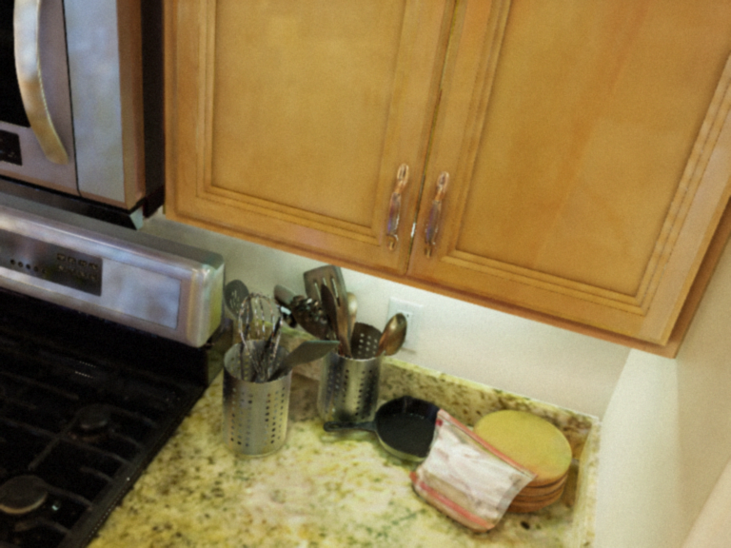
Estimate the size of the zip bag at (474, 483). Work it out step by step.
Real size ≈ 17.1 cm
Edges: (427, 451), (508, 506)
Size in the image = √((508 - 427)² + (506 - 451)²) = 98 px
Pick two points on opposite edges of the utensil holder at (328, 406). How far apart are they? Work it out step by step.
Real size ≈ 19.5 cm
Edges: (346, 421), (358, 321)
Size in the image = √((358 - 346)² + (421 - 321)²) = 101 px
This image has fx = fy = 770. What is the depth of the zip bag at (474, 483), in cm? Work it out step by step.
Distance = focal length × real size / size in the image = 770 × 17.1 / 98 = 134.4 cm
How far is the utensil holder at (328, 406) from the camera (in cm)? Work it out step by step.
Distance = focal length × real size / size in the image = 770 × 19.5 / 101 = 148.7 cm
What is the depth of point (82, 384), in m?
1.552
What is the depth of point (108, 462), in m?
1.396
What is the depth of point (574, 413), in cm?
148.6
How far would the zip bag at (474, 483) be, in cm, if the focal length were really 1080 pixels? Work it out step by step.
Distance = focal length × real size / size in the image = 1080 × 17.1 / 98 = 188.4 cm
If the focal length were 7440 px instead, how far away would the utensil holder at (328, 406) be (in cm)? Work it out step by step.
Distance = focal length × real size / size in the image = 7440 × 19.5 / 101 = 1436.4 cm
